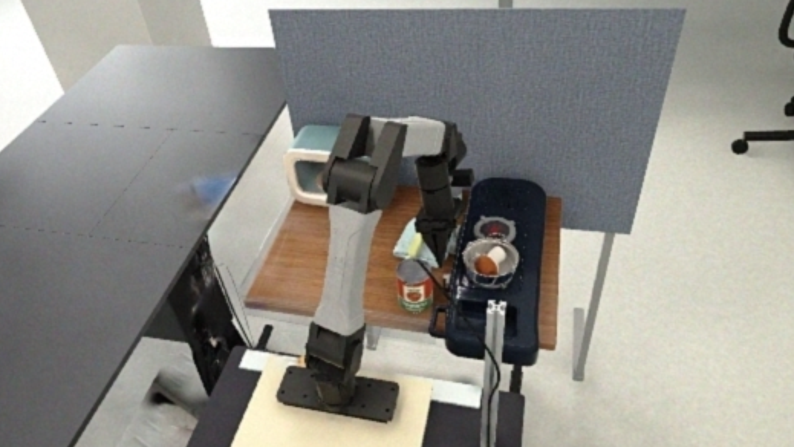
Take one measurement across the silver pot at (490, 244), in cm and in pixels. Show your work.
Physical size ≈ 10.3 cm
Opposite edges: (467, 272), (515, 248)
Size in the image = √((515 - 467)² + (272 - 248)²) = 54 px
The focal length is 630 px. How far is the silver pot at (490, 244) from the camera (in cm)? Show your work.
Depth = focal length × physical size / size in the image = 630 × 10.3 / 54 = 120.2 cm
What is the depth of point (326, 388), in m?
0.996
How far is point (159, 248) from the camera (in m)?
1.335
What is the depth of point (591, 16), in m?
1.109
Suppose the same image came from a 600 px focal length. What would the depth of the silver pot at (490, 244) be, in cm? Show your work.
Depth = focal length × physical size / size in the image = 600 × 10.3 / 54 = 114.4 cm
